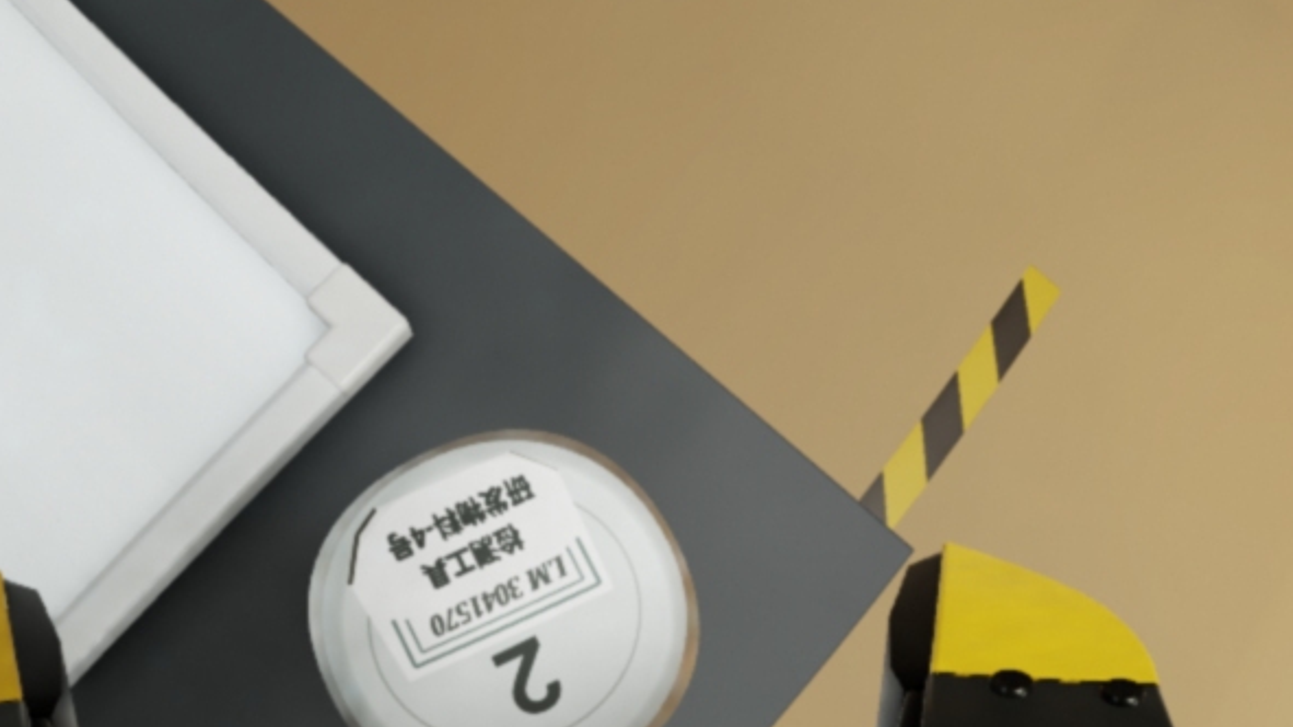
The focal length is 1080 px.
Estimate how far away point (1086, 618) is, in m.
0.087
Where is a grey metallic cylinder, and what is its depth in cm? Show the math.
Location: (552, 609)
Edges: (335, 703), (673, 534)
Span in the image = √((673 - 335)² + (703 - 534)²) = 378 px
Real span ≈ 4.9 cm
Distance = focal length × real span / span in the image = 1080 × 4.9 / 378 = 14.0 cm
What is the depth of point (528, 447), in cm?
14.0
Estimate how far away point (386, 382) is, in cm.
35.5
